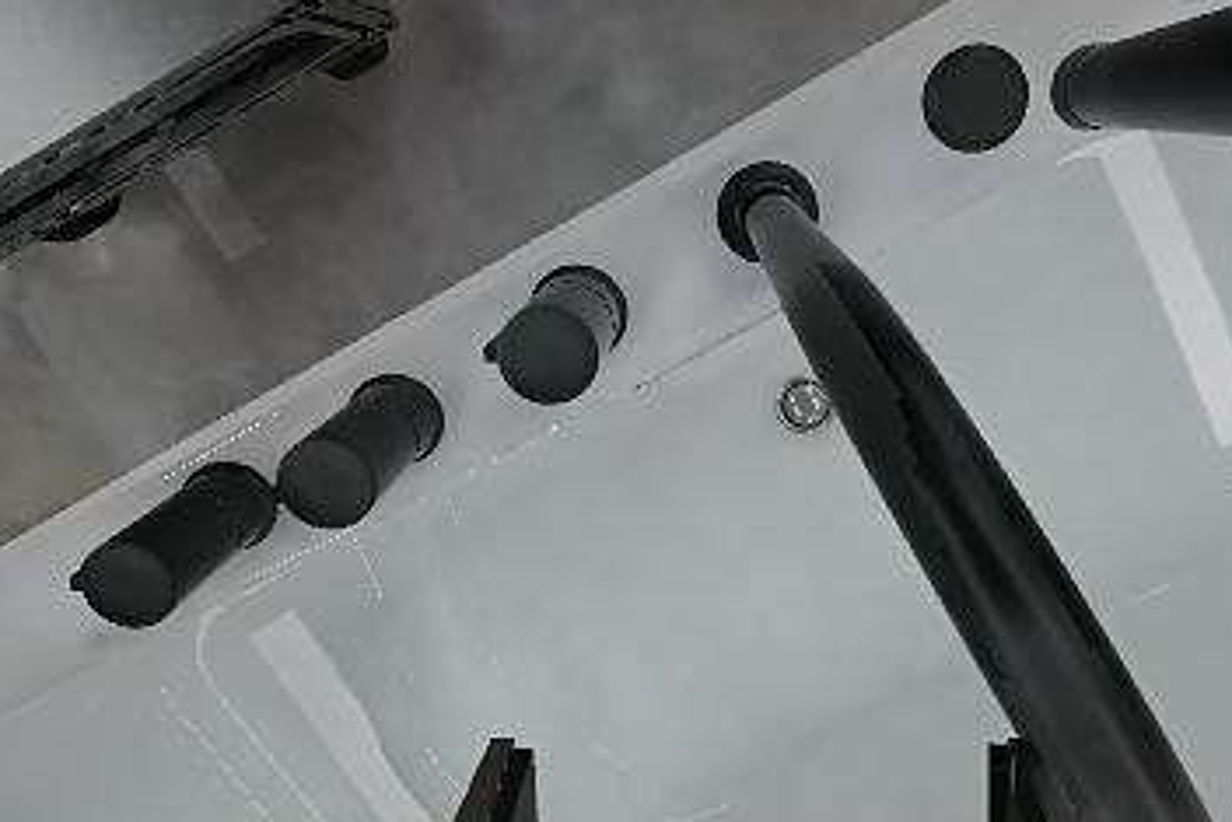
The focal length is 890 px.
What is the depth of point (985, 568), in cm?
15.4
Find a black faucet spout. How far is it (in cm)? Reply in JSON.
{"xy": [1111, 750], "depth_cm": 14.8}
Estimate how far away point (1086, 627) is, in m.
0.152
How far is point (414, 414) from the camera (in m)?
0.402
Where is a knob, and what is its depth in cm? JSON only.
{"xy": [565, 309], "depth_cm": 33.3}
